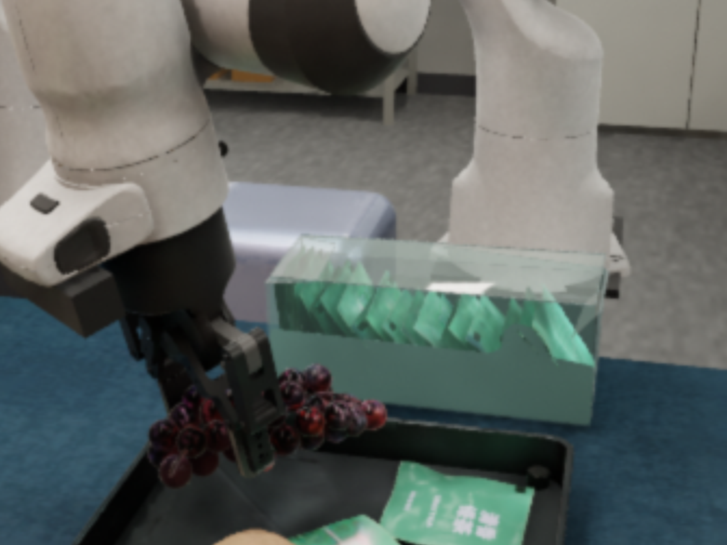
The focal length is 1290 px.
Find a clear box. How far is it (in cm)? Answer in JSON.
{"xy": [444, 336], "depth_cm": 93.0}
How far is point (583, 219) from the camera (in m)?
1.163
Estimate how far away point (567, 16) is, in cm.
113.4
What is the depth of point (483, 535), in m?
0.780
